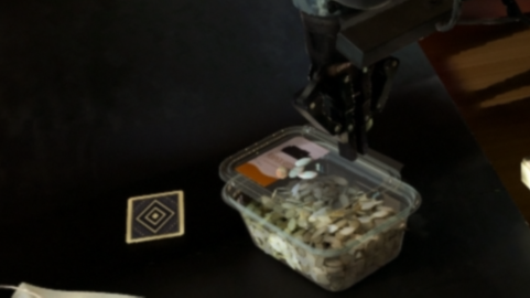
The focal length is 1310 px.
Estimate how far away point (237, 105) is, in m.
1.666
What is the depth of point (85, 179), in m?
1.548
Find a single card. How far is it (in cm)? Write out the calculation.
Position in the image: (143, 220)
Edge pixels: (126, 220), (183, 212)
Size in the image = √((183 − 126)² + (220 − 212)²) = 58 px
Real size ≈ 6.4 cm
Distance from the camera = focal length × real size / size in the image = 1310 × 6.4 / 58 = 144.6 cm
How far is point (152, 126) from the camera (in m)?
1.643
